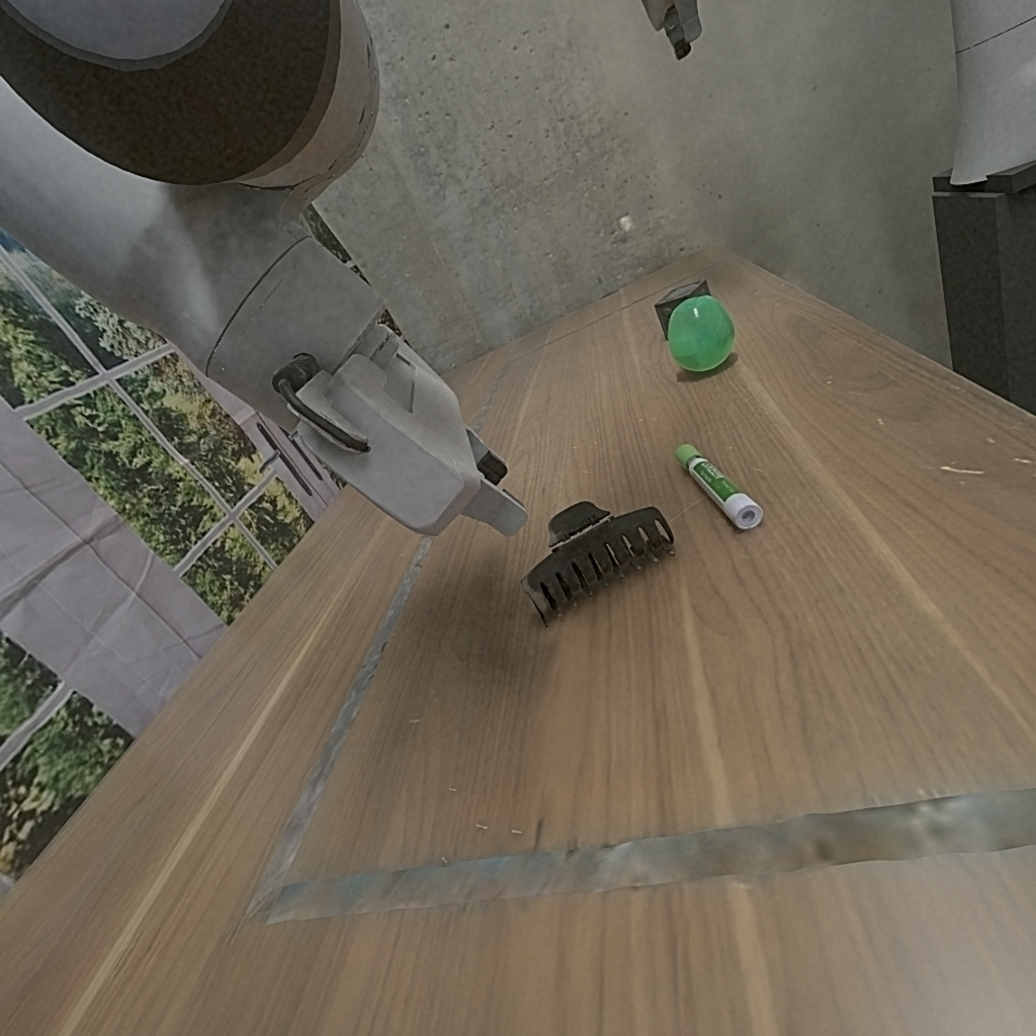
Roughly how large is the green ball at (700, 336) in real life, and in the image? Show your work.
Physical span ≈ 7.9 cm
Edge pixels: (683, 301), (715, 366)
Apparent span = √((715 - 683)² + (366 - 301)²) = 72 px
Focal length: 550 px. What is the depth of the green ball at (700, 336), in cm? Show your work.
Distance from the camera = focal length × physical span / apparent span = 550 × 7.9 / 72 = 60.3 cm
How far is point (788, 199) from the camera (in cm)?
114.9
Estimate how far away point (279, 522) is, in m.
0.772
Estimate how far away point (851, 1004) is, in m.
0.158
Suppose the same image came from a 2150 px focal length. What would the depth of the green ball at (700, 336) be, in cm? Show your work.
Distance from the camera = focal length × physical span / apparent span = 2150 × 7.9 / 72 = 235.9 cm
